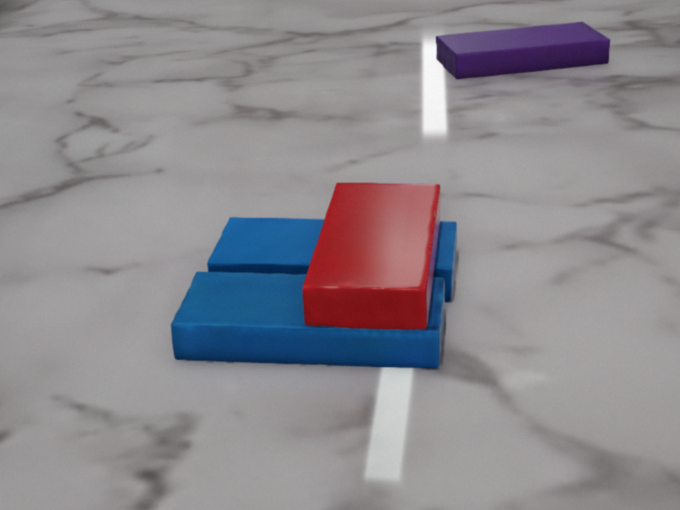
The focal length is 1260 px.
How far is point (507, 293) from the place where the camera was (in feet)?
0.725

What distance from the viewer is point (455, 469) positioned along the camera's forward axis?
174mm

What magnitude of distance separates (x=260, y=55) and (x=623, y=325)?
0.591ft

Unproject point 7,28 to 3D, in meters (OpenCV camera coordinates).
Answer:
(-0.106, -0.072, 0.398)

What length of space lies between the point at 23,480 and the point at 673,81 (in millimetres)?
212

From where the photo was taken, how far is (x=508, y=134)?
11.54 inches

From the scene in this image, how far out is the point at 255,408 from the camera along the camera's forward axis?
19.0cm

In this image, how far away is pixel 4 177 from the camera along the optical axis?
280mm

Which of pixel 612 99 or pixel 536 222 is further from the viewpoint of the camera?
pixel 612 99

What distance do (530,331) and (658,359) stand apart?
0.021 metres

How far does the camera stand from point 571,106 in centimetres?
30.9

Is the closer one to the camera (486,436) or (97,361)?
(486,436)

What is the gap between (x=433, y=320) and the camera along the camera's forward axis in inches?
7.82

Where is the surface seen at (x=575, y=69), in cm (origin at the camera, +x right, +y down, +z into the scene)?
(6.3, -4.9, 33.6)

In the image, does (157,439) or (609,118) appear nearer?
(157,439)

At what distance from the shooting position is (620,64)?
1.109 ft

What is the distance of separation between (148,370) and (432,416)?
47 millimetres
